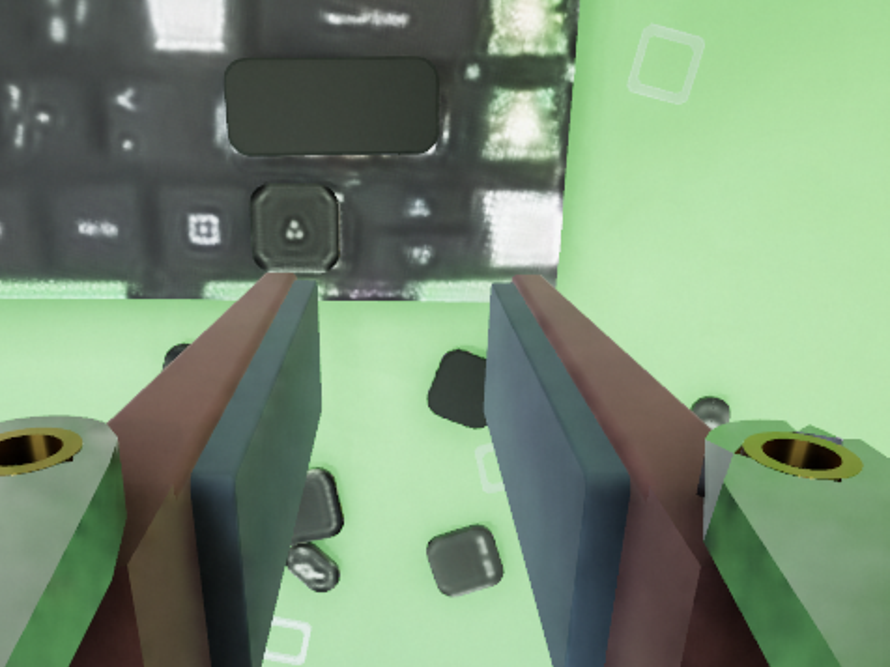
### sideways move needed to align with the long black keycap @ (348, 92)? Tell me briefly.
Looks like 0.010 meters to the left.

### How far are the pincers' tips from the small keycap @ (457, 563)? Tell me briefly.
Estimated at 0.078 meters.

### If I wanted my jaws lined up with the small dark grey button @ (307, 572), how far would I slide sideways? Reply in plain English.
Roughly 0.022 meters to the left for the small dark grey button @ (307, 572).

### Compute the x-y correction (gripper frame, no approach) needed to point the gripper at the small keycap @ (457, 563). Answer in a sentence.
The in-plane displacement from the gripper axis to the small keycap @ (457, 563) amounts to 0.012 meters to the right and 0.064 meters down.

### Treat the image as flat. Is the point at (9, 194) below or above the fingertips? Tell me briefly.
The point at (9, 194) appears above the fingertips in the image.

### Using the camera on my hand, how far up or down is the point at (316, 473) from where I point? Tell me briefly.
A correction of 0.043 meters down.

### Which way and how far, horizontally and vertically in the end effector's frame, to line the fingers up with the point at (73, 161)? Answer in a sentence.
To center the point at (73, 161) on the tool axis, the gripper moves 0.062 meters to the left and 0.021 meters up.

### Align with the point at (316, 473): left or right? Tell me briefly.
Left.

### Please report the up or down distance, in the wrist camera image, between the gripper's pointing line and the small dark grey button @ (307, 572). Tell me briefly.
About 0.066 meters down.

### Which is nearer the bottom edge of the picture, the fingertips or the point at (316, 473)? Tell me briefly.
The point at (316, 473) is closer to the bottom edge than the fingertips.

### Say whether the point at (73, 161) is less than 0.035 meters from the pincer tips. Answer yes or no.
no

